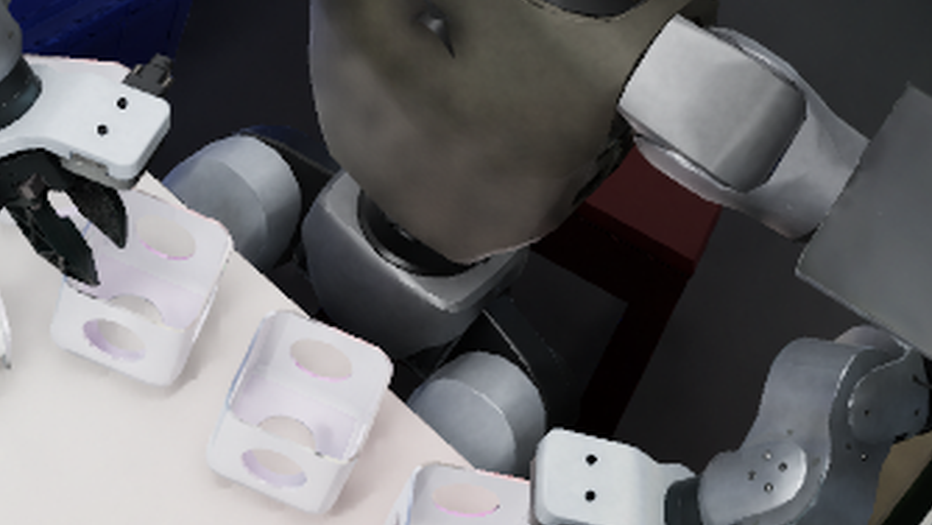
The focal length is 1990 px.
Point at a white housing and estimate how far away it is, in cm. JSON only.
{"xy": [71, 325], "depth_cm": 113.8}
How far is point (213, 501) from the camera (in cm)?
114.5
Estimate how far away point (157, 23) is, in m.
1.989
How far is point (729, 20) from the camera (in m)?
2.577
